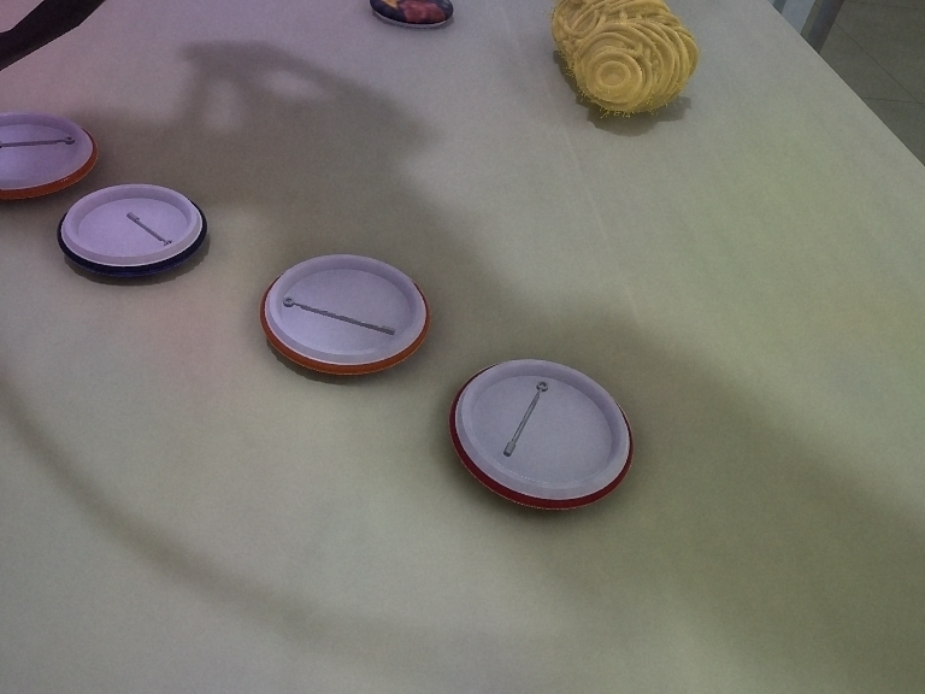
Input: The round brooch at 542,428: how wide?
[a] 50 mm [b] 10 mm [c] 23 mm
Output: [a] 50 mm
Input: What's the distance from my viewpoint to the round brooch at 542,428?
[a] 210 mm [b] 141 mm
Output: [a] 210 mm
